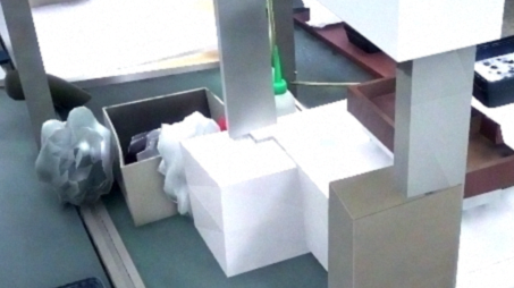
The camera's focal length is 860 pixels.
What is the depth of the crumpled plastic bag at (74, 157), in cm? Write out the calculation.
Physical span ~ 15.7 cm
Edge pixels: (74, 107), (74, 204)
Span in pixels = 204 - 107 = 97 px
Distance from the camera = focal length * physical span / span in pixels = 860 * 15.7 / 97 = 139.2 cm
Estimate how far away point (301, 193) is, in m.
1.23
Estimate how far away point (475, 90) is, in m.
1.08
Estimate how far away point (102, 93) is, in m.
1.72
